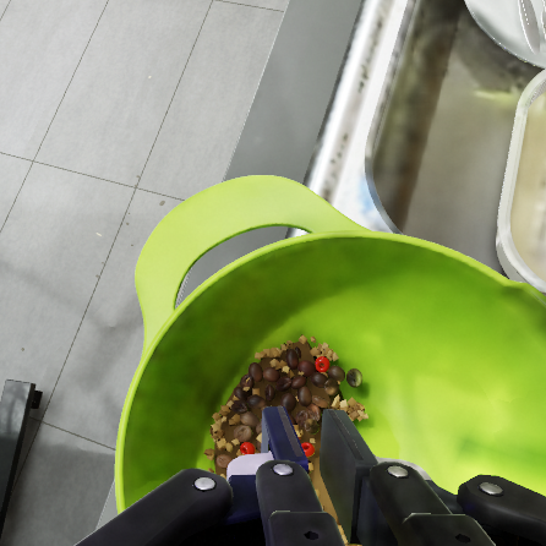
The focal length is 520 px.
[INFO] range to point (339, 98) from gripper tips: 249 mm
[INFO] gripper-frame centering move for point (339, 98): right: 57 mm, up: 138 mm
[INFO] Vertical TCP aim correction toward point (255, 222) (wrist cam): up
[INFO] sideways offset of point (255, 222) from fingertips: left: 8 mm
